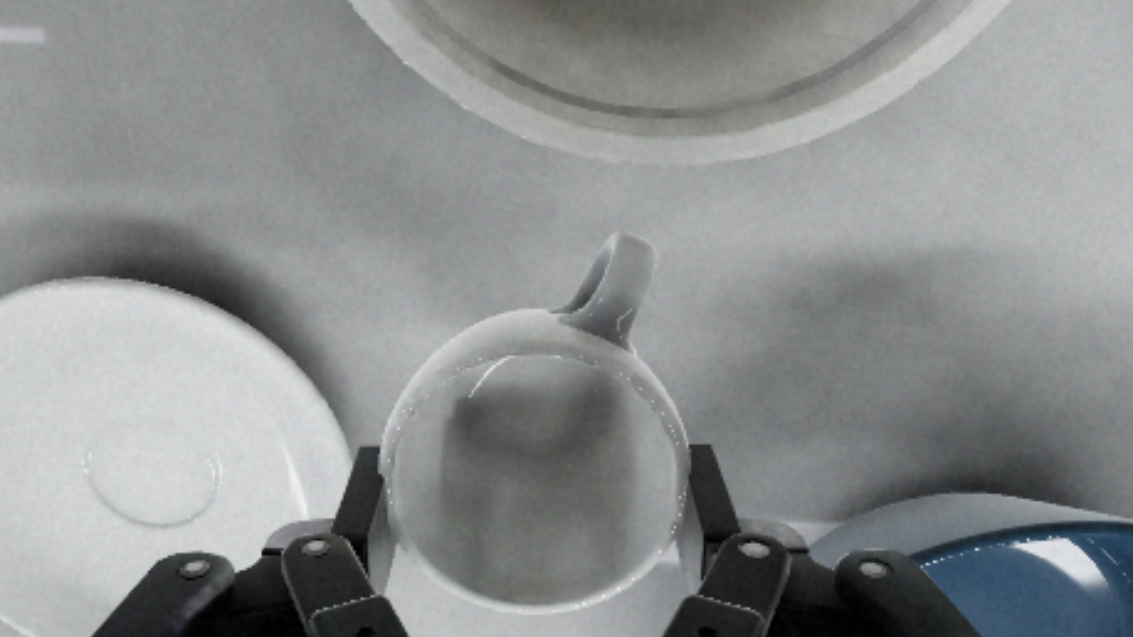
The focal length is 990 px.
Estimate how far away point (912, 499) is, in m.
0.279
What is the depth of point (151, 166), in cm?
25.0
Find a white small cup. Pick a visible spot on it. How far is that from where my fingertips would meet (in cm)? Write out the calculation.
Where the fingertips would meet: at (535, 475), depth ≈ 21.7 cm
White small cup: at (556, 433), depth ≈ 24.1 cm
Ahead = object depth − fingertip depth = 24.1 − 21.7 = 2.4 cm
Right of the fingertips ≈ 0.5 cm
Down from the fingertips ≈ -0.8 cm
Total distance = √(ahead² + right² + down²) = √(2.4² + 0.5² + (-0.8)²) = 2.6 cm
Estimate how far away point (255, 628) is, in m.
0.162
